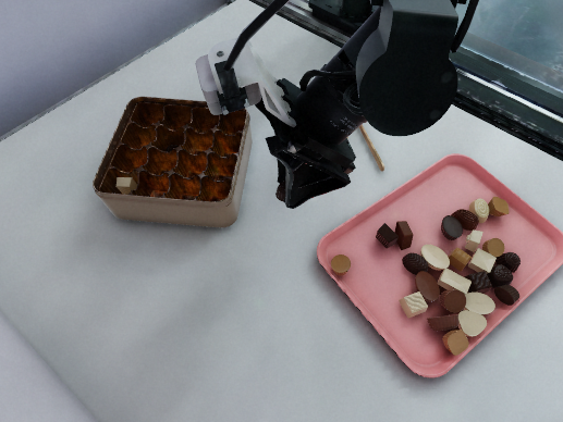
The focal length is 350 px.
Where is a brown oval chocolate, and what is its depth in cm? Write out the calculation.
Location: (426, 285)
Edge pixels: (415, 275), (438, 297)
Size in pixels = sqrt((438 - 415)^2 + (297 - 275)^2) = 32 px
True size ≈ 3.9 cm
Depth = focal length * true size / size in pixels = 350 * 3.9 / 32 = 42.7 cm
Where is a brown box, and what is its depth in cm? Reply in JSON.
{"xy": [131, 202], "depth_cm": 45.6}
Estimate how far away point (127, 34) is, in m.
0.701
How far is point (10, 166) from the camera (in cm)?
53.7
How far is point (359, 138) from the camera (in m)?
0.587
